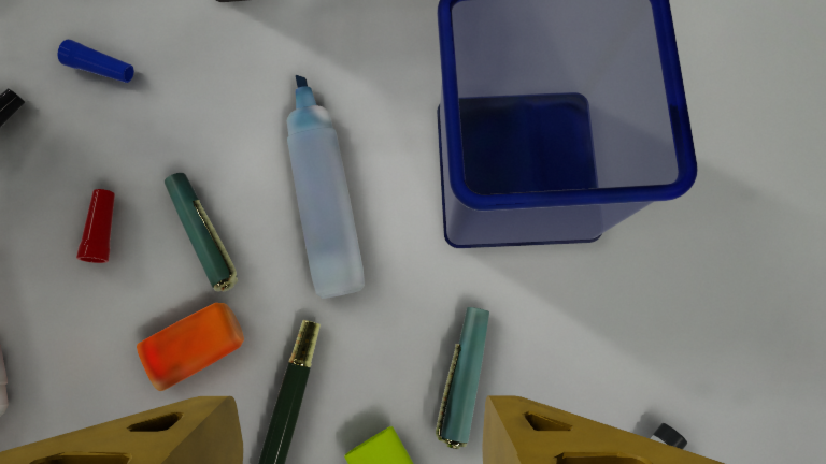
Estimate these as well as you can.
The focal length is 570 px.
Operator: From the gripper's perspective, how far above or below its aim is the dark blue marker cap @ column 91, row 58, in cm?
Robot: 1.9 cm up in the wrist view.
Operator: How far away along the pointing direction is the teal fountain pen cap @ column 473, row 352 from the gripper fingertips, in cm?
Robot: 14.2 cm forward.
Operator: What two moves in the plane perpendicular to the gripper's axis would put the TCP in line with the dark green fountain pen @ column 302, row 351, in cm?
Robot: Go 4.3 cm left and 9.7 cm down.
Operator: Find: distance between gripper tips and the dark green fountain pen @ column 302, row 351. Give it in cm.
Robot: My estimate: 17.9 cm.
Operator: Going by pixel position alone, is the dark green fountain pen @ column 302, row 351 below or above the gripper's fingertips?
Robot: The dark green fountain pen @ column 302, row 351 appears above the gripper's fingertips in the picture.
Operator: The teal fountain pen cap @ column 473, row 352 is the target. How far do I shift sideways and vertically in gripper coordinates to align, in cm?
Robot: Move 3.6 cm right and 9.7 cm down.
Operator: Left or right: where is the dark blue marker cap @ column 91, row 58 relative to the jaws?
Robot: That's left.
